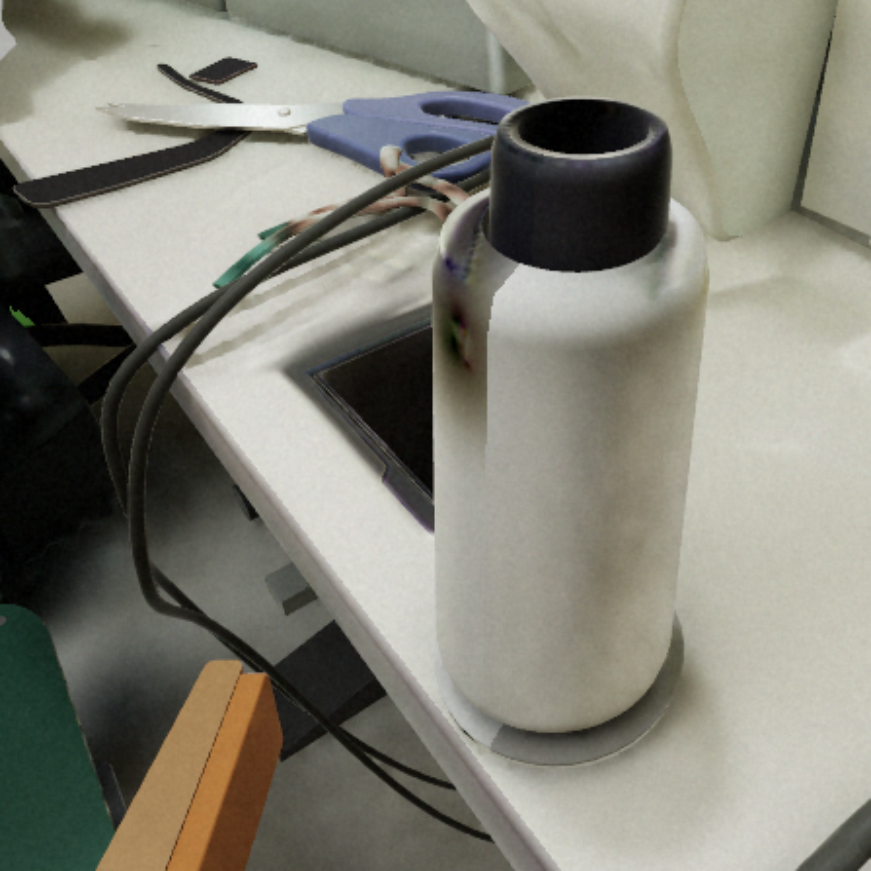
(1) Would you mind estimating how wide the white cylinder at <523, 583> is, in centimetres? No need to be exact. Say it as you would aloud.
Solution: four centimetres
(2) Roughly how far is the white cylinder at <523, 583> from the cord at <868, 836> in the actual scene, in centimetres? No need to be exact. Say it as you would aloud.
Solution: seven centimetres
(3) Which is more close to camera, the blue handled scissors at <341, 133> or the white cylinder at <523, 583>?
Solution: the white cylinder
